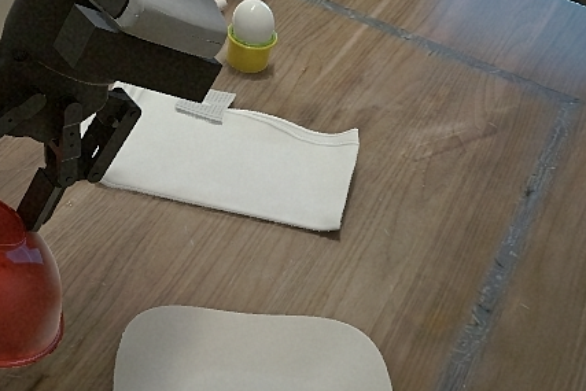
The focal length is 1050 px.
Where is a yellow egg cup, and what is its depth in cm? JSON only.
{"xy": [238, 54], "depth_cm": 110.6}
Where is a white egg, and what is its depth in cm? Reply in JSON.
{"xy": [255, 26], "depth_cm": 108.1}
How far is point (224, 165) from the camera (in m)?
0.99
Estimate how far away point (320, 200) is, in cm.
96.2
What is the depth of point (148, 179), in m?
0.96
